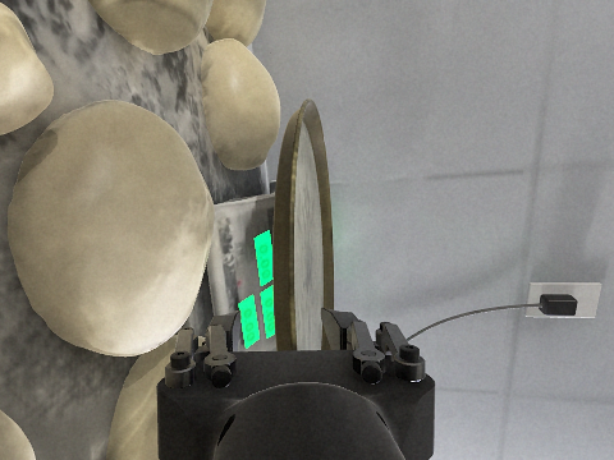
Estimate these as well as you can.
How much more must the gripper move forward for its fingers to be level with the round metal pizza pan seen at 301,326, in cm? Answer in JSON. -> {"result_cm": 14.7}
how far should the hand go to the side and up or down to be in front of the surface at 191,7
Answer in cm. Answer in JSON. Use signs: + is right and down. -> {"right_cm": -7.1, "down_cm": -23.7}
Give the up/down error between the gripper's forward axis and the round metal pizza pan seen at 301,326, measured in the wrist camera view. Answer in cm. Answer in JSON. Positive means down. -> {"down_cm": 6.0}
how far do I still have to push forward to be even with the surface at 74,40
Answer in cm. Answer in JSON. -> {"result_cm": 1.1}
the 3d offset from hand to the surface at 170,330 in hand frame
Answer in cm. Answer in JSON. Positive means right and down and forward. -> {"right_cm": -7.9, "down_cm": 1.6, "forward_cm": 1.6}
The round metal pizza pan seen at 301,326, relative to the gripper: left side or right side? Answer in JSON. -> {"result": "right"}
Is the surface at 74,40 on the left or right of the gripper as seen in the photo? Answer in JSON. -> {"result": "left"}
